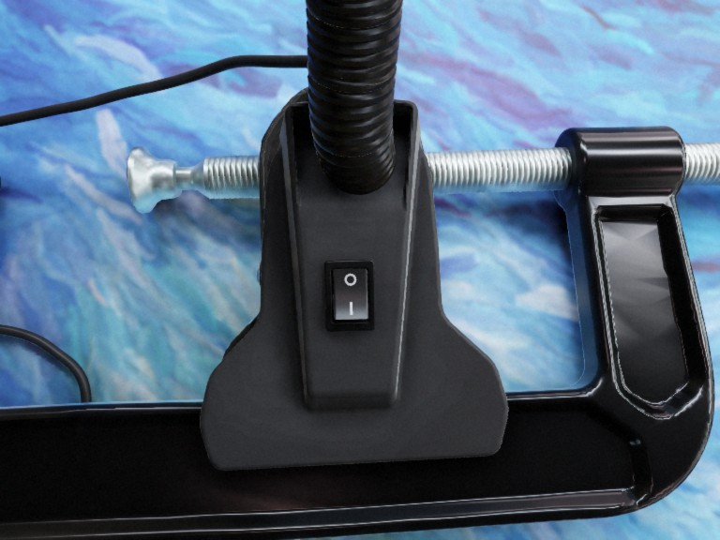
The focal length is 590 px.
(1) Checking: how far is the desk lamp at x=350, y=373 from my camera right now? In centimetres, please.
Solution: 17.2 centimetres.
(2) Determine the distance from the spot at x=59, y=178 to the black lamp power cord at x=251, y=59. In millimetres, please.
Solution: 104 millimetres.
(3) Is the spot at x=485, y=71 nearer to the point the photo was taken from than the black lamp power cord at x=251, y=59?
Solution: No.
